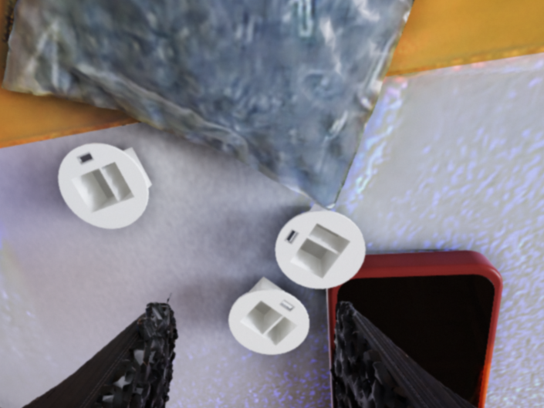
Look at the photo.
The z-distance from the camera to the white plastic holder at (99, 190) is 15.1 centimeters.
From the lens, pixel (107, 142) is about 14.8 centimeters away.
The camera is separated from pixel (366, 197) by 15.1 centimeters.
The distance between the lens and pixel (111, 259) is 17.0 centimeters.
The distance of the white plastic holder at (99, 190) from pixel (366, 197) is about 10.4 centimeters.
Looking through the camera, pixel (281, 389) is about 19.5 centimeters away.
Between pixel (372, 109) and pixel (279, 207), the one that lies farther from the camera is pixel (279, 207).
